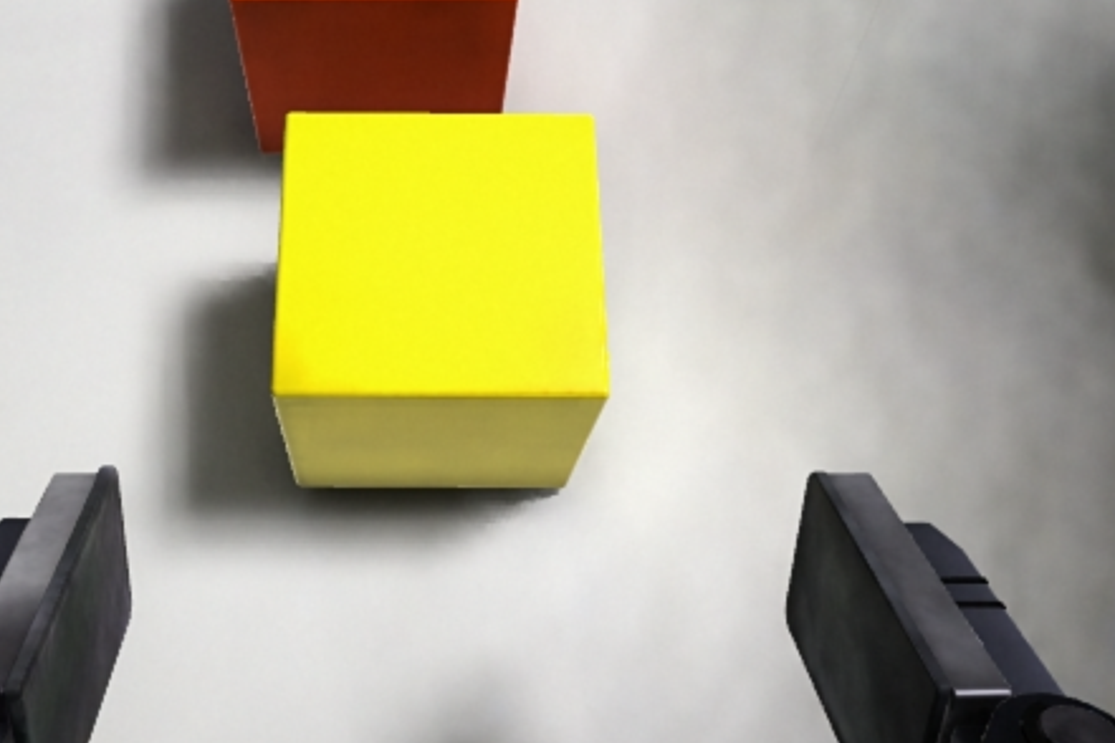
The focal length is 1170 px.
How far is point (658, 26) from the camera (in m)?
0.256
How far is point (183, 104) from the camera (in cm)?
24.8
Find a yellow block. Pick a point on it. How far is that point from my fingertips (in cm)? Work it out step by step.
Where the fingertips would meet: at (457, 493), depth: about 14.6 cm
Yellow block: at (385, 380), depth: about 17.2 cm
Ahead = object depth - fingertip depth = 17.2 - 14.6 = 2.6 cm
Right of the fingertips: about -0.9 cm
Down from the fingertips: about -1.4 cm
Straight-line distance = sqrt(ahead^2 + right^2 + down^2) = sqrt(2.6^2 + (-0.9)^2 + (-1.4)^2) = 3.1 cm
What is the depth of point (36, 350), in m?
0.227
